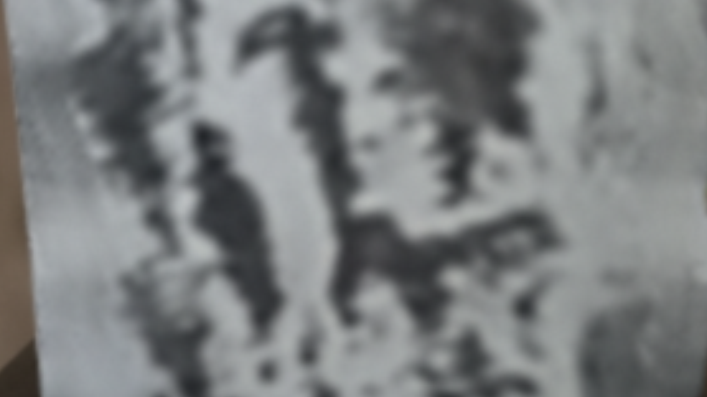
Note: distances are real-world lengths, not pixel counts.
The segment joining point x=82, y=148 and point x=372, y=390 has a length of 3.2 cm.
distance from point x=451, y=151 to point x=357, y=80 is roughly 1.0 cm
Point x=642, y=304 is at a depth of 8.1 cm.
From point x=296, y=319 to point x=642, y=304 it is 3.0 cm.
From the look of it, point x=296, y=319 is 8.2 cm from the camera.
